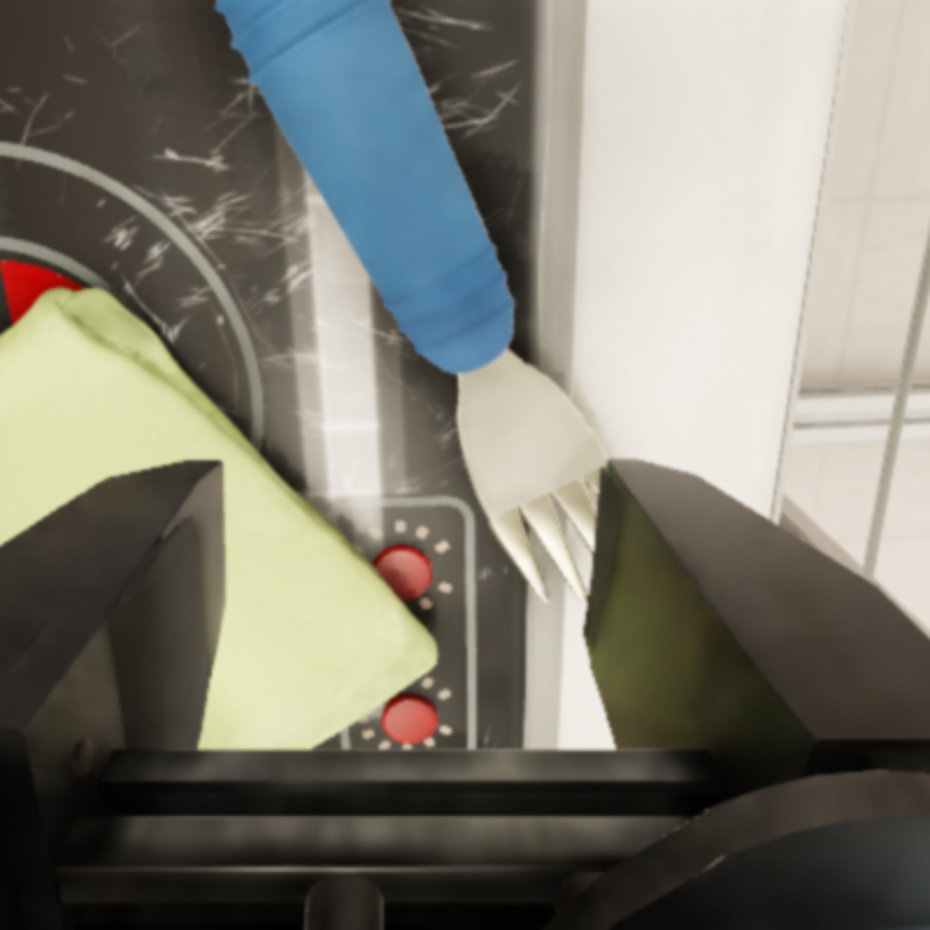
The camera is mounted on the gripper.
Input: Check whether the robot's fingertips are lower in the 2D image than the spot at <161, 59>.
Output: Yep
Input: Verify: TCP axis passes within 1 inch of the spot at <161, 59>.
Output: Nope
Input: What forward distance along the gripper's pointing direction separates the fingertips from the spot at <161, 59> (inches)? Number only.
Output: 2.3
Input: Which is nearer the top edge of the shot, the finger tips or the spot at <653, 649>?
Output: The finger tips
